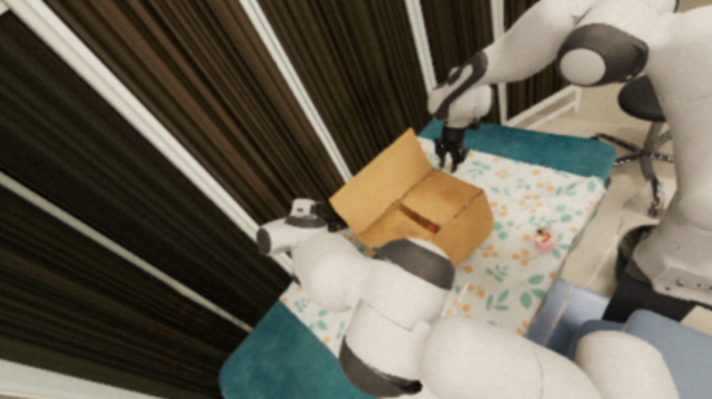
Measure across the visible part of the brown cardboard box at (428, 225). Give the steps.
Physical span ~ 41.2 cm
Opposite edges: (366, 164), (463, 260)
Span in the image = sqrt((463 - 366)**2 + (260 - 164)**2) = 136 px
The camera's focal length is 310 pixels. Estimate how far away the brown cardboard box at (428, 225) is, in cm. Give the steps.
Depth = focal length * physical span / span in the image = 310 * 41.2 / 136 = 93.9 cm
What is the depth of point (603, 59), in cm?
48.1
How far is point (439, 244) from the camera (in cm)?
89.0
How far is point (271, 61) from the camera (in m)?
1.210
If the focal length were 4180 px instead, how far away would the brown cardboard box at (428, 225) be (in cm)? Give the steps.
Depth = focal length * physical span / span in the image = 4180 * 41.2 / 136 = 1266.3 cm
